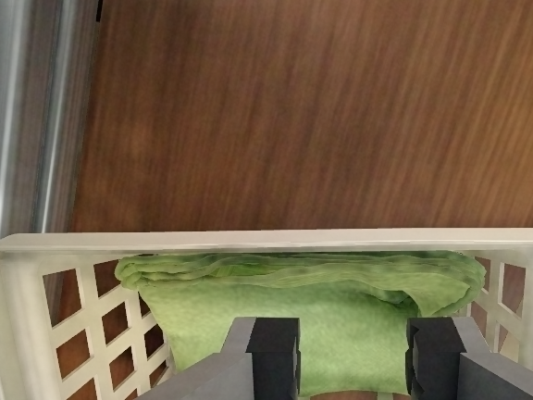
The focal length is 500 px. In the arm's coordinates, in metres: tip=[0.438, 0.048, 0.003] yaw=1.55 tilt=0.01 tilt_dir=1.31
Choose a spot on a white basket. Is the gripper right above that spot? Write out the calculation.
White basket: at (20, 318)
Spot straight below the gripper: (348, 278)
Offset right in the picture ≈ -0.087 m
Offset up in the picture ≈ -0.002 m
Picture right, in the arm's axes = (cos(yaw), sin(yaw)) = (cos(1.55), sin(1.55)) = (0.021, 1.000)
Picture up, in the arm's axes = (-sin(yaw), cos(yaw)) = (-1.000, 0.021)
Move = offset right · picture right + offset up · picture up = -0.087 · (0.021, 1.000) + (-0.002) · (-1.000, 0.021) = (0.000, -0.087) m
Target = tip + move = (0.438, 0.048) + (0.000, -0.087) = (0.438, -0.039) m
Distance to move = √(0.000² + (-0.087)²) = 0.087 m
Lined up (within 0.02 m)? 0.087 ≥ 0.02, so no
